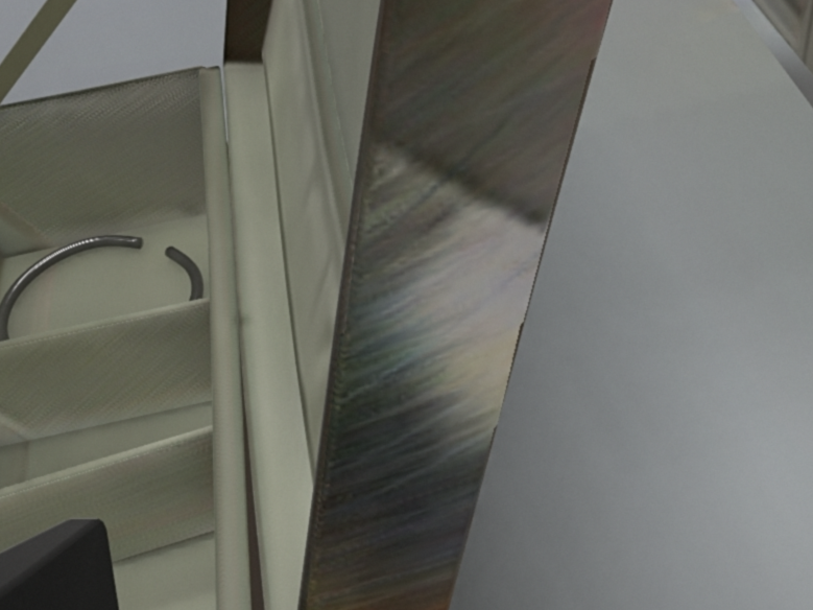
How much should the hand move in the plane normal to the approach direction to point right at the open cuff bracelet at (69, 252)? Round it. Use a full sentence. It's 15 centimeters left and 10 centimeters down in the gripper's frame.
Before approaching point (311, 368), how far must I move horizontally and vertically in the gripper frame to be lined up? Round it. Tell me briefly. Go 4 centimeters left and 7 centimeters down.
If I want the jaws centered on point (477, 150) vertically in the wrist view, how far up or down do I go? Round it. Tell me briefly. Estimate: 2 centimeters up.
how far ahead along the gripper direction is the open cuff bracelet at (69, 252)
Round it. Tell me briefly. That'd be 29 centimeters.
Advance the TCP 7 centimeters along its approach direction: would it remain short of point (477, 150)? nope
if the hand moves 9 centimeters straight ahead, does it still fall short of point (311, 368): yep
